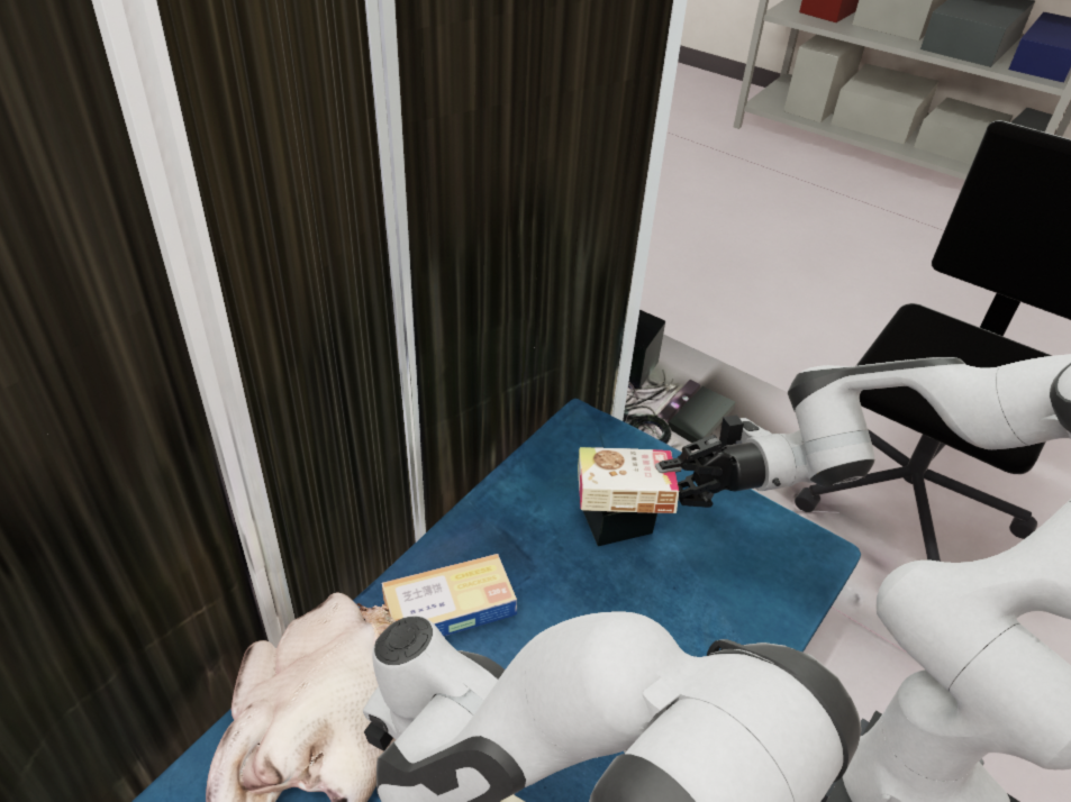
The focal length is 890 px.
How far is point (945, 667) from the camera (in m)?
0.988
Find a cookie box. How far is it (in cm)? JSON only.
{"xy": [627, 477], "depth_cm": 139.9}
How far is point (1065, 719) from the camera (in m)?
0.907
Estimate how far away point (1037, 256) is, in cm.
217.5
